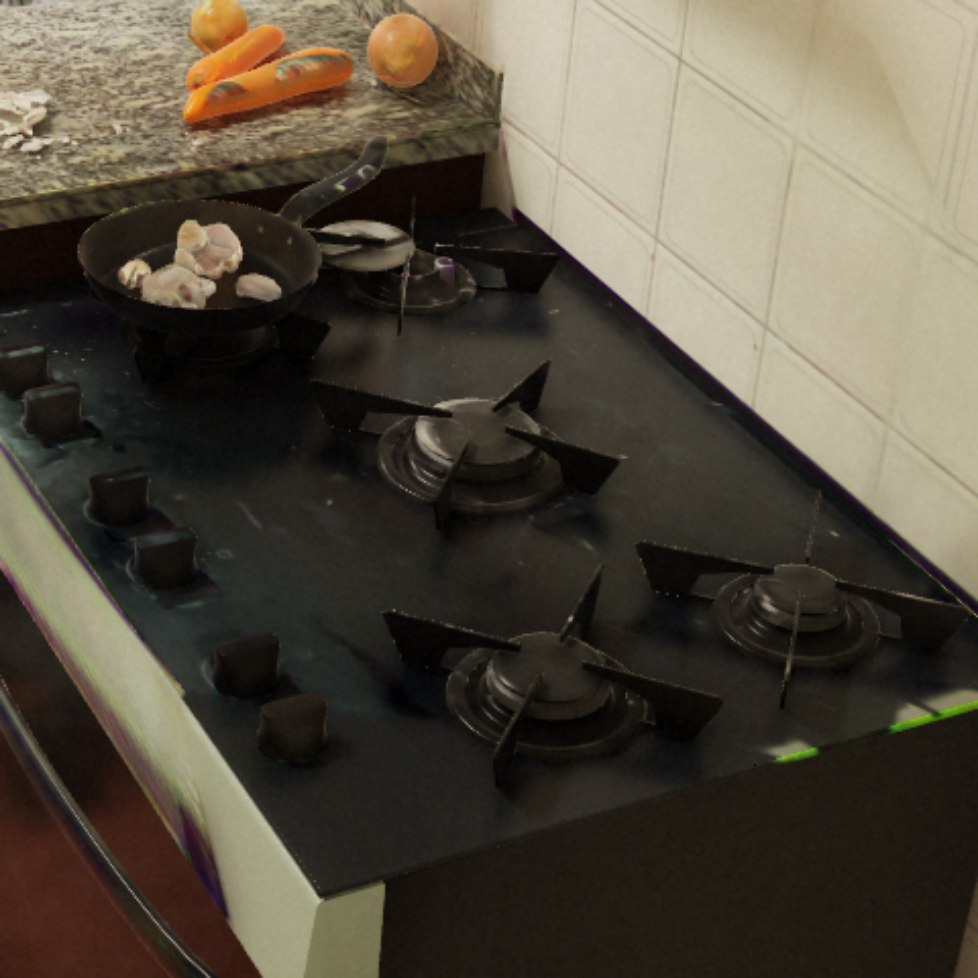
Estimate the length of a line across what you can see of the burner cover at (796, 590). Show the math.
Real span ~ 5.7 cm
Edges: (759, 590), (845, 590)
Apparent span = 845 - 759 = 86 px
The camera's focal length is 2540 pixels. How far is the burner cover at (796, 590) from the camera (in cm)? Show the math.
Distance from the camera = focal length * real span / apparent span = 2540 * 5.7 / 86 = 168.3 cm
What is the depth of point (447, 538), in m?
1.734
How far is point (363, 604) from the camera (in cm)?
166.1
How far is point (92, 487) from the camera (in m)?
1.709
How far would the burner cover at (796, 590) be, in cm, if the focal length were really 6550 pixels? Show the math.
Distance from the camera = focal length * real span / apparent span = 6550 * 5.7 / 86 = 434.1 cm
